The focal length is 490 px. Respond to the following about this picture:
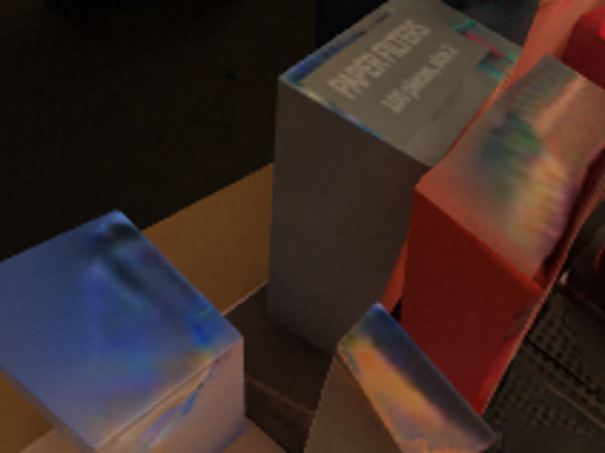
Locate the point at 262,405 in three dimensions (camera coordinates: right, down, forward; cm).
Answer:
(-1.8, 9.5, 25.3)

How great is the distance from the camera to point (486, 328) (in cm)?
13.3

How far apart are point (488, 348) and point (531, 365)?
0.572 ft

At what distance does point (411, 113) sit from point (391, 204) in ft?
0.105

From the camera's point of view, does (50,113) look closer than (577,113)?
No

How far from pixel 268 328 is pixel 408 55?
6.43 inches

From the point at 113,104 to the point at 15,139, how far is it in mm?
276

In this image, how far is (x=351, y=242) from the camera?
20.3cm

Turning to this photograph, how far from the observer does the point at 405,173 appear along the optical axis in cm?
16.4

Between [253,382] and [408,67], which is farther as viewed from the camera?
[253,382]

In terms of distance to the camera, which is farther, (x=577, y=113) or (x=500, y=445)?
(x=500, y=445)

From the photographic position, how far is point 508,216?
0.395ft

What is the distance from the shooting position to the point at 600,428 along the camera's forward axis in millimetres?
251

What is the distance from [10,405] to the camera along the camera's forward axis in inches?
9.99

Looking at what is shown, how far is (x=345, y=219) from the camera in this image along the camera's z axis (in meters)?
0.197

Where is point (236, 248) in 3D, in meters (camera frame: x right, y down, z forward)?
(-0.035, 0.016, 0.327)

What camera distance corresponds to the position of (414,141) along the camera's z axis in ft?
0.538
